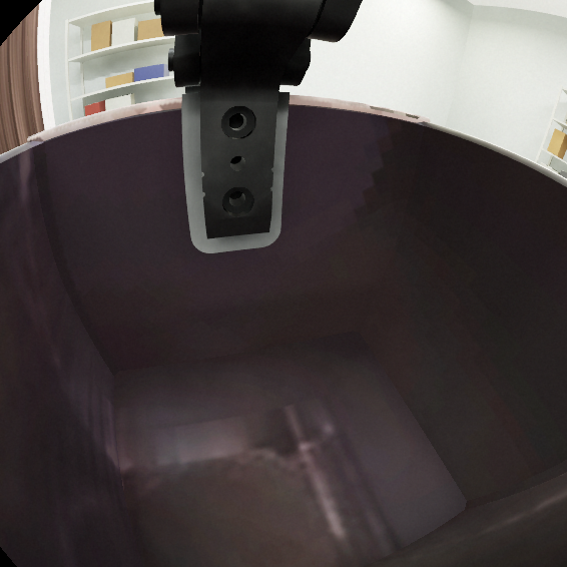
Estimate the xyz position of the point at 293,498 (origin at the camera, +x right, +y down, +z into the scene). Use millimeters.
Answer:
(1, 67, 69)

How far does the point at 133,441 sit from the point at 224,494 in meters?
0.039

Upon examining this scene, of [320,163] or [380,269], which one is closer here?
[320,163]

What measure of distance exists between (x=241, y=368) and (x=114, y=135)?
93 millimetres

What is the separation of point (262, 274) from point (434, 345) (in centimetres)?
6.0

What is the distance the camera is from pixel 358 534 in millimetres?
58

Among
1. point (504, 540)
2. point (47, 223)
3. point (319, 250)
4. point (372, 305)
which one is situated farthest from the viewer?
point (372, 305)

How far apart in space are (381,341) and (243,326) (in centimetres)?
5.7

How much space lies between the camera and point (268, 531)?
6.0 cm

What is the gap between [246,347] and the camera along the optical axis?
115mm

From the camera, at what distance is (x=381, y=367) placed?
11.1cm

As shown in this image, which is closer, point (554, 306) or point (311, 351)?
point (554, 306)

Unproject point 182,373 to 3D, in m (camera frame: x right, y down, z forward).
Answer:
(-0.042, 0.036, 0.106)

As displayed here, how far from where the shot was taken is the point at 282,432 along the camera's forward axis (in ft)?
0.290

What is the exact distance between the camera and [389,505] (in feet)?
0.213

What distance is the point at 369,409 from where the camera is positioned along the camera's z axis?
0.095 meters

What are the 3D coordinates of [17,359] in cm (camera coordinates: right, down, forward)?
(-5.5, 1.4, 3.7)

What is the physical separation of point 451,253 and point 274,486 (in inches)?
3.51

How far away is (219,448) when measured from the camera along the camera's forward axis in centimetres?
8.2

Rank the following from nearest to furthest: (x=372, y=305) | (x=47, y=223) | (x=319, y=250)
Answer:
1. (x=47, y=223)
2. (x=319, y=250)
3. (x=372, y=305)

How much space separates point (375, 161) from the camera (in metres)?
0.071

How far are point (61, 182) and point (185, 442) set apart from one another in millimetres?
88

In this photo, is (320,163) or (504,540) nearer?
(504,540)
